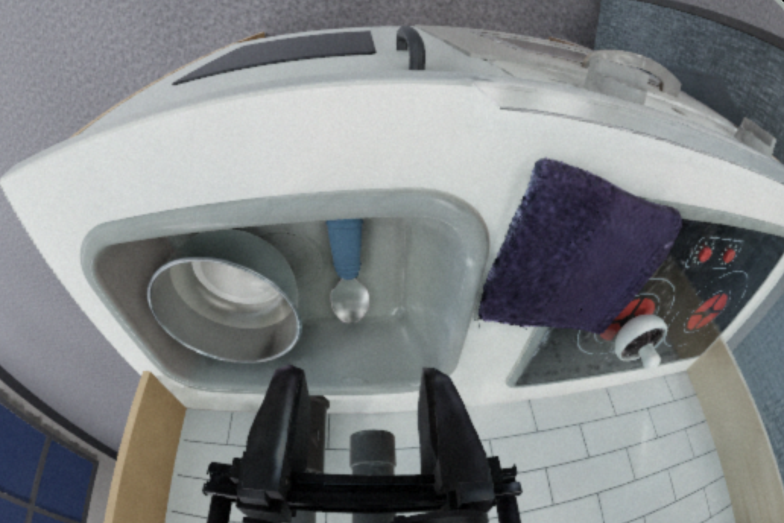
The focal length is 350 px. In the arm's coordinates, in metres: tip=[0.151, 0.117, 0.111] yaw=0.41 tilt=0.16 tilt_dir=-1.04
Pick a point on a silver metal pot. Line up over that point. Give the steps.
Silver metal pot: at (236, 285)
Where the gripper would land: (362, 194)
Offset right in the picture ≈ -0.107 m
Offset up in the picture ≈ -0.080 m
Picture right, in the arm's axes = (cos(yaw), sin(yaw)) = (cos(0.41), sin(0.41)) = (0.917, 0.399)
Picture up, in the arm's axes = (-sin(yaw), cos(yaw)) = (-0.399, 0.917)
Move = offset right * picture right + offset up * picture up = -0.107 * (0.917, 0.399) + (-0.080) * (-0.399, 0.917) = (-0.066, -0.116) m
Target = tip + move = (0.151, 0.117) + (-0.066, -0.116) = (0.085, 0.001) m
Distance to move = sqrt((-0.066)^2 + (-0.116)^2) = 0.133 m
Lined up to begin with (within 0.02 m)? 0.133 >= 0.02, so no
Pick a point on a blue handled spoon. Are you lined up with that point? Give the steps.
Blue handled spoon: at (347, 251)
Where the gripper would land: (362, 194)
Offset right in the picture ≈ -0.011 m
Offset up in the picture ≈ -0.033 m
Picture right, in the arm's axes = (cos(yaw), sin(yaw)) = (cos(0.41), sin(0.41)) = (0.917, 0.399)
Picture up, in the arm's axes = (-sin(yaw), cos(yaw)) = (-0.399, 0.917)
Move = offset right * picture right + offset up * picture up = -0.011 * (0.917, 0.399) + (-0.033) * (-0.399, 0.917) = (0.003, -0.035) m
Target = tip + move = (0.151, 0.117) + (0.003, -0.035) = (0.154, 0.082) m
Distance to move = sqrt(0.003^2 + (-0.035)^2) = 0.035 m
Lined up (within 0.02 m)? 0.035 >= 0.02, so no
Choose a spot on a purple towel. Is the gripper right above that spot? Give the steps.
Purple towel: at (596, 244)
Where the gripper would land: (362, 194)
Offset right in the picture ≈ 0.119 m
Offset up in the picture ≈ 0.023 m (measured in the arm's xy plane; from this camera angle, the point appears below the landing spot)
Picture right, in the arm's axes = (cos(yaw), sin(yaw)) = (cos(0.41), sin(0.41)) = (0.917, 0.399)
Picture up, in the arm's axes = (-sin(yaw), cos(yaw)) = (-0.399, 0.917)
Move = offset right * picture right + offset up * picture up = 0.119 * (0.917, 0.399) + 0.023 * (-0.399, 0.917) = (0.100, 0.069) m
Target = tip + move = (0.151, 0.117) + (0.100, 0.069) = (0.251, 0.186) m
Distance to move = sqrt(0.100^2 + 0.069^2) = 0.121 m
Lined up (within 0.02 m)? 0.121 >= 0.02, so no
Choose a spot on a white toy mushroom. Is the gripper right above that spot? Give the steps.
White toy mushroom: at (641, 330)
Where the gripper would land: (362, 194)
Offset right in the picture ≈ 0.194 m
Offset up in the picture ≈ -0.041 m
Picture right, in the arm's axes = (cos(yaw), sin(yaw)) = (cos(0.41), sin(0.41)) = (0.917, 0.399)
Picture up, in the arm's axes = (-sin(yaw), cos(yaw)) = (-0.399, 0.917)
Move = offset right * picture right + offset up * picture up = 0.194 * (0.917, 0.399) + (-0.041) * (-0.399, 0.917) = (0.194, 0.040) m
Target = tip + move = (0.151, 0.117) + (0.194, 0.040) = (0.345, 0.157) m
Distance to move = sqrt(0.194^2 + 0.040^2) = 0.198 m
Lined up (within 0.02 m)? 0.198 >= 0.02, so no
